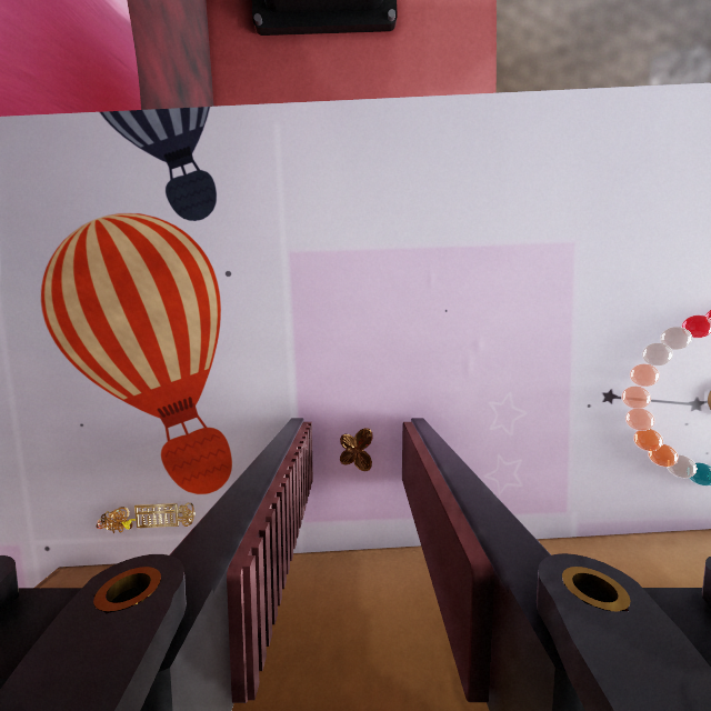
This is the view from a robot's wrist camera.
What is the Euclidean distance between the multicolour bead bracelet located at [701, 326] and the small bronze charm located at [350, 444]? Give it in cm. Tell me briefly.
Looks like 12.0 cm.
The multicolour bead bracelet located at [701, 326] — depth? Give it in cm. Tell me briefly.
Around 10.8 cm.
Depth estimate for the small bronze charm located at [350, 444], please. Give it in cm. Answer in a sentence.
It's roughly 11.7 cm from the lens.
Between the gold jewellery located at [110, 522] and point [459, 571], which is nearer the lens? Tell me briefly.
Looks like point [459, 571].
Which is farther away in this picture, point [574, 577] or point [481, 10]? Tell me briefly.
Probably point [481, 10].
